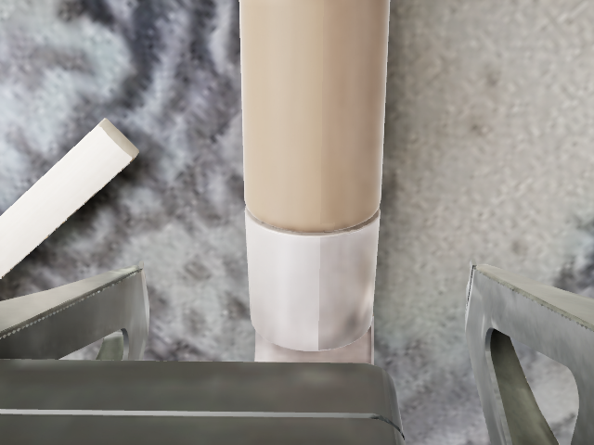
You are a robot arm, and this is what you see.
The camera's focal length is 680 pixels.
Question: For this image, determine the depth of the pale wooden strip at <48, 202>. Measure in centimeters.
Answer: Somewhere near 17 cm.

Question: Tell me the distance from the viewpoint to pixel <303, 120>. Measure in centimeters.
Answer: The depth is 14 cm.

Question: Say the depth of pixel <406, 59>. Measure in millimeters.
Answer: The depth is 165 mm.

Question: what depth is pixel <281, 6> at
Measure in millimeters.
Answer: 129 mm, roughly.

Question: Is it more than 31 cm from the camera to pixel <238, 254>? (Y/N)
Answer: N

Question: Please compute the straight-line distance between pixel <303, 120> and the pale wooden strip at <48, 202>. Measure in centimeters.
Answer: Best guess: 8 cm.

